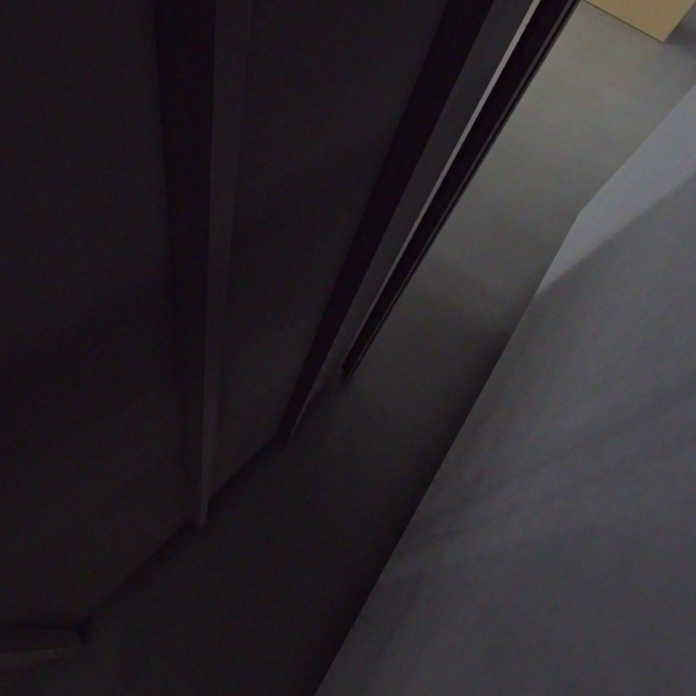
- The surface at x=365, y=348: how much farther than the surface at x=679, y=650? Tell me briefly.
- by 0.208 meters
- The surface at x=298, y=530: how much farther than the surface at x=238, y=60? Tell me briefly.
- by 0.189 meters
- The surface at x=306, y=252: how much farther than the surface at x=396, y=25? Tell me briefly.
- by 0.035 meters
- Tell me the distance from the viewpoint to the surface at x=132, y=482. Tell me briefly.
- 0.116 meters from the camera.
